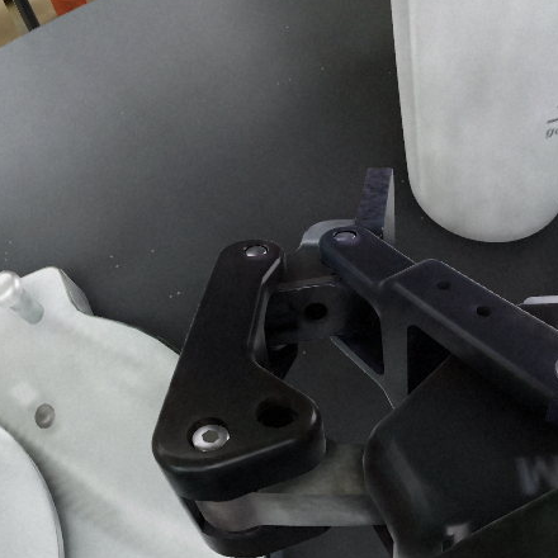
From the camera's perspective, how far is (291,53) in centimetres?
27.6

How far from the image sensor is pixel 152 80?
28.6 centimetres

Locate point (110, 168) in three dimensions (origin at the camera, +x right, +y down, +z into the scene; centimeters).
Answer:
(-8.4, -5.0, 26.2)

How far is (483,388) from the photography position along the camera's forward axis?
0.08 m

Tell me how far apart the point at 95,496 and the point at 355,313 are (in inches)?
4.52

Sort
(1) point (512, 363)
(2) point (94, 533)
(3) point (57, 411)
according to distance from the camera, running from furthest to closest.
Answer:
1. (3) point (57, 411)
2. (2) point (94, 533)
3. (1) point (512, 363)

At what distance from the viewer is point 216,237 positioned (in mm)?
232

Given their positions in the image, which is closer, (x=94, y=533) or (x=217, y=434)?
(x=217, y=434)

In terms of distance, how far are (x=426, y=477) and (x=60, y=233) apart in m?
0.22

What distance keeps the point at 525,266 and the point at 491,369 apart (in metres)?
0.14

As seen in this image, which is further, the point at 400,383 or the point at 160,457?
the point at 400,383

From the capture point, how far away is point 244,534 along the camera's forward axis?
0.267 ft

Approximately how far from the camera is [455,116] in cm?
14.7

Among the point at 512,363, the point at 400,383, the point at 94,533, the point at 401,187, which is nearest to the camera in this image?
the point at 512,363

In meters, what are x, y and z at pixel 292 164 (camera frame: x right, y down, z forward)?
(0.006, -0.050, 0.242)

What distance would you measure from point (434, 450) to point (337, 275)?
0.165 feet

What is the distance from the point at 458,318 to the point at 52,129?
267 millimetres

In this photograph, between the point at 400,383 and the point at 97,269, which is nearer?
the point at 400,383

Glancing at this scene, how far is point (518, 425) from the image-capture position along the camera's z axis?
0.229 feet

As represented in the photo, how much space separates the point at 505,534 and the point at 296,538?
1.94 inches

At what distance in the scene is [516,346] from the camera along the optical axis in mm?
74

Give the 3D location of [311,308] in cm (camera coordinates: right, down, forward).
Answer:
(0.7, 0.6, 11.6)

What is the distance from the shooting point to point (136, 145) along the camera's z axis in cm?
26.5
